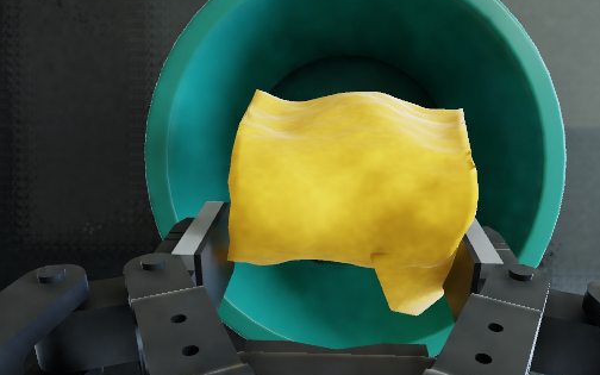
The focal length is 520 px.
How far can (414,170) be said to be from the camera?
13.2 centimetres

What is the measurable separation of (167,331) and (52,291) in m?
0.034

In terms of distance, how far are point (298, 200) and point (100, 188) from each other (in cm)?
22.5

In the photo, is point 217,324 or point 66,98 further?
point 66,98

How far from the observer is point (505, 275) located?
0.106 m

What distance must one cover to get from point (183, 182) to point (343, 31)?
0.110 m

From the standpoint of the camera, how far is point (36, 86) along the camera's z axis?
0.317m

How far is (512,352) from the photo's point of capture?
0.240 feet

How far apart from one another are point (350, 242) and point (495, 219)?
0.129m

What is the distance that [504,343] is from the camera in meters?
0.075

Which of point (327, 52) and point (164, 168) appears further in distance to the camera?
point (327, 52)

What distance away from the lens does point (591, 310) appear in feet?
0.321

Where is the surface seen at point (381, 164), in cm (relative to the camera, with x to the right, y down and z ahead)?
(2.1, -0.5, 13.4)

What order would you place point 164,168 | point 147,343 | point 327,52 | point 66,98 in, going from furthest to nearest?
point 66,98
point 327,52
point 164,168
point 147,343

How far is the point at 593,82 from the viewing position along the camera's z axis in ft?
0.965

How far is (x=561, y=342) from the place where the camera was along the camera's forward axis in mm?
100

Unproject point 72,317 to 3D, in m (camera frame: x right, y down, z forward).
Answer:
(-0.044, 0.026, 0.104)
